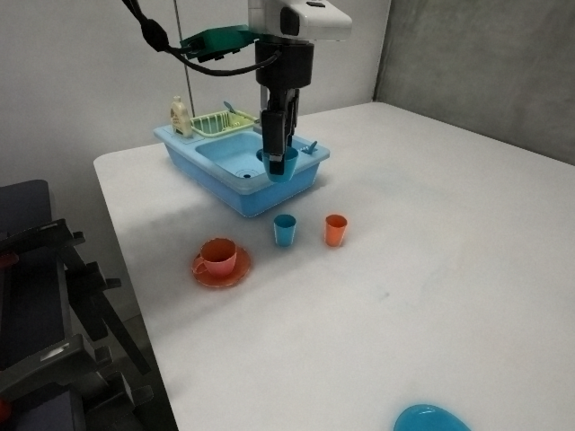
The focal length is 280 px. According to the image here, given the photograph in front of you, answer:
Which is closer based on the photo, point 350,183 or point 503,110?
point 350,183

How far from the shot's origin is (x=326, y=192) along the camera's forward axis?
688mm

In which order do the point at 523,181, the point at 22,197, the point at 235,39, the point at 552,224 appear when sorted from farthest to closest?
the point at 523,181
the point at 552,224
the point at 22,197
the point at 235,39

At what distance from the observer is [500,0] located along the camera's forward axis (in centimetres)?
88.3

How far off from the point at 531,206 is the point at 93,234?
1.260 meters

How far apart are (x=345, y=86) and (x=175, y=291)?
43.63 inches

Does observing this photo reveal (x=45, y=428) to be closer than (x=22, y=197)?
Yes

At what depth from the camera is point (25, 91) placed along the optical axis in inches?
25.62

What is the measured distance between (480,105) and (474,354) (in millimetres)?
986

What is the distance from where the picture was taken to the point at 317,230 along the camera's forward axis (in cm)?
57.3

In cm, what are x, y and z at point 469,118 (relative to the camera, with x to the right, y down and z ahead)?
(69.8, -37.0, 106.5)

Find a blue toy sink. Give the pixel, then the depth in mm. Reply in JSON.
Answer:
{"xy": [245, 175], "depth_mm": 676}

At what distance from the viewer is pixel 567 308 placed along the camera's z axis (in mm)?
443

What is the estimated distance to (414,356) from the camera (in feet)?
1.222

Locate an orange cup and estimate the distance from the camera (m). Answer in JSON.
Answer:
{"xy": [222, 252], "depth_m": 0.488}

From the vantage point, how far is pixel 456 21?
39.29 inches

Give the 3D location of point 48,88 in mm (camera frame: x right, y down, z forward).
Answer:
(-578, -307, 670)

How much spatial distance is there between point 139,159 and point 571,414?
3.183 feet

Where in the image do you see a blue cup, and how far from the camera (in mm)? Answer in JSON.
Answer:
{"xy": [283, 236], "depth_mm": 508}

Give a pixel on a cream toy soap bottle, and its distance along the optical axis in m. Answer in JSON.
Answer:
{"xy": [182, 127], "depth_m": 0.649}

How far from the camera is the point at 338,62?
1115 mm
